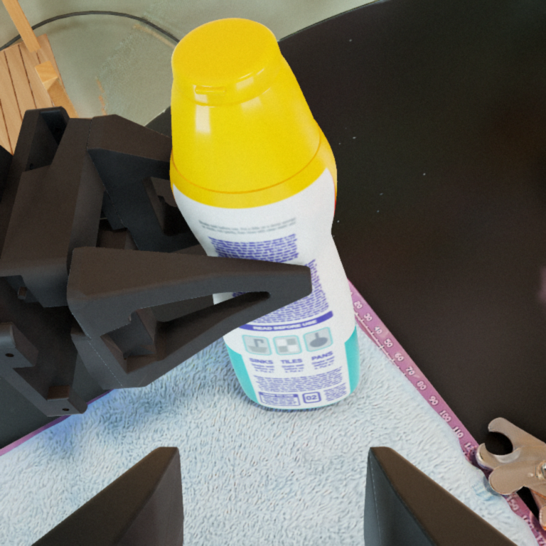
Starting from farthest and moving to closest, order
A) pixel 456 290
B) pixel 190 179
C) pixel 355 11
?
pixel 355 11 → pixel 456 290 → pixel 190 179

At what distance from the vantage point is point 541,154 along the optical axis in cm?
40.9

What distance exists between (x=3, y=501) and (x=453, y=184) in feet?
1.06

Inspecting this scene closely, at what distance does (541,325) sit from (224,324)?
204mm

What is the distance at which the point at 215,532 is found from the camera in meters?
0.30

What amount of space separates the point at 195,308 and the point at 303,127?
0.724 feet

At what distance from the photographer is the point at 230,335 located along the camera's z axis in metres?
0.26

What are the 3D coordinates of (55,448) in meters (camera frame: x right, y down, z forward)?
(-0.117, 0.094, 0.331)

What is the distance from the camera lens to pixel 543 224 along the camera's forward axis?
14.91 inches

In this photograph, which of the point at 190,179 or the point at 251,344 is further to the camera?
the point at 251,344

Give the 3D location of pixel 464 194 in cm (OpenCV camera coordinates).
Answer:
(12.4, -5.1, 39.9)

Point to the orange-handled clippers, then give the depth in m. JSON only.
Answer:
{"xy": [525, 448], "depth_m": 0.295}

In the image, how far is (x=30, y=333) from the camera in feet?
0.68

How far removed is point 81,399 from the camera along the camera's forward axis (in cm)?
22.8

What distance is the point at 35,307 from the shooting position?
0.21 m

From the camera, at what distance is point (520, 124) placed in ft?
1.40

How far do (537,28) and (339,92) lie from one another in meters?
0.16

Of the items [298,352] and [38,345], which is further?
[298,352]
